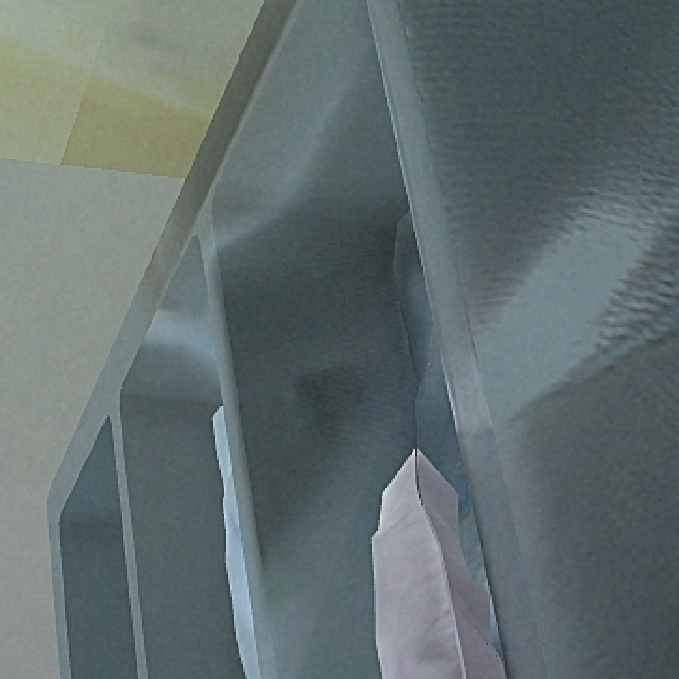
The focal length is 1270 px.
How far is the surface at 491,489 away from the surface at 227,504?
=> 0.179 m.
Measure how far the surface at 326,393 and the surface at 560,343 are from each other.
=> 0.125 m.
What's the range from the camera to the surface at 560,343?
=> 0.222 m.
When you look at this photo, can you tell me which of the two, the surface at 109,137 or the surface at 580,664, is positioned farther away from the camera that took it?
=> The surface at 109,137.
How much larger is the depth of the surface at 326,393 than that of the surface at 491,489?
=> 0.130 m.
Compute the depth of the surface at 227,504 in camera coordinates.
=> 0.377 m.
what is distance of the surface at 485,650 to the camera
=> 0.146 m.
